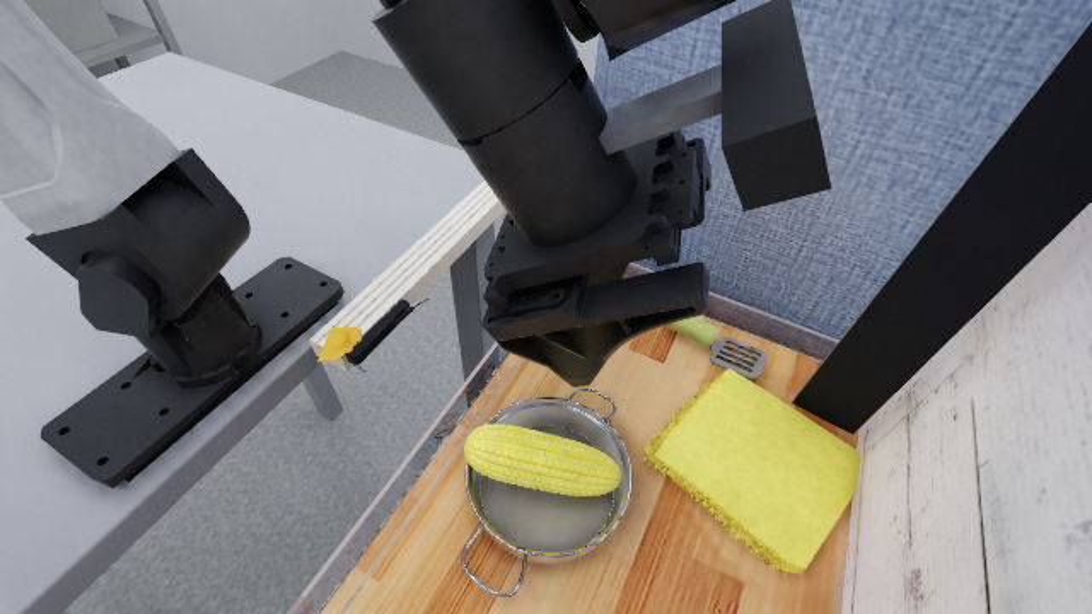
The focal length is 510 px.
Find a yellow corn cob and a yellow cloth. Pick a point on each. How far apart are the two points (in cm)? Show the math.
Yellow corn cob: at (524, 454), depth ~ 29.7 cm
Yellow cloth: at (809, 471), depth ~ 33.8 cm
Offset in the image plane ~ 18.7 cm
Depth offset = 33.8 - 29.7 = 4.1 cm
Straight-line distance = sqrt(offset in the image plane**2 + depth offset**2) = sqrt(18.7**2 + 4.1**2) = 19.1 cm
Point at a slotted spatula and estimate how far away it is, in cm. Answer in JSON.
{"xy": [702, 330], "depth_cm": 40.6}
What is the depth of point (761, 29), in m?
0.185
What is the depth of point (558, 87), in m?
0.179
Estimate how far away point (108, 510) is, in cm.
31.0
